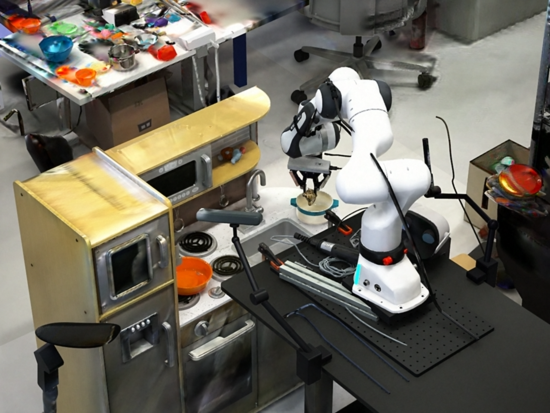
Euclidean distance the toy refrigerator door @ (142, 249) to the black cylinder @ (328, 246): 0.55 m
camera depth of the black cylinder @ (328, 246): 3.87 m
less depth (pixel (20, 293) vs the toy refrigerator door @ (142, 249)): the toy refrigerator door @ (142, 249)
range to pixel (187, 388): 4.13 m
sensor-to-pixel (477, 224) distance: 5.28 m
